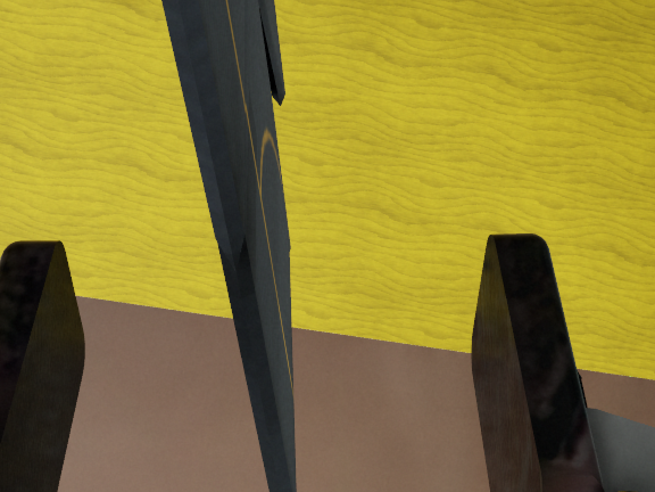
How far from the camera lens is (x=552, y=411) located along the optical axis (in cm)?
10.4

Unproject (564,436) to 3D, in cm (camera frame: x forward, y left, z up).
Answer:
(10.1, -2.3, -1.8)

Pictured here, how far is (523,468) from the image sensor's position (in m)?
0.11

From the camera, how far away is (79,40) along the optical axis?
0.53 meters

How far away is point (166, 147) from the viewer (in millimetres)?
542

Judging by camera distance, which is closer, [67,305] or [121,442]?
[67,305]

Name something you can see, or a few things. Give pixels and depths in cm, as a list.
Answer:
- dark trousers [248, 175]: 16.1 cm

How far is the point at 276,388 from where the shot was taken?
0.18 metres

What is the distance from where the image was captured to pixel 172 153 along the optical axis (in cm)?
54.3

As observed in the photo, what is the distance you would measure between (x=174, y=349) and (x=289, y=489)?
0.47 metres

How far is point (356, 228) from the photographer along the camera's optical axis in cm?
55.3

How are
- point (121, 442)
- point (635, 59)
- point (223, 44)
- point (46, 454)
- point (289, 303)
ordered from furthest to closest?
point (121, 442)
point (635, 59)
point (289, 303)
point (223, 44)
point (46, 454)

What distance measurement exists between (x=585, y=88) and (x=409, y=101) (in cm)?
9.2

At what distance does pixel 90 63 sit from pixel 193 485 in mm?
283

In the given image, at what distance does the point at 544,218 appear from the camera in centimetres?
55.5

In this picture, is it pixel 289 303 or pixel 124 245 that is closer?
pixel 289 303

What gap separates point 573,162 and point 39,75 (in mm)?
281

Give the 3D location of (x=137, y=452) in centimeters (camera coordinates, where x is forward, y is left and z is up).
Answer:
(66.3, 12.1, -13.1)
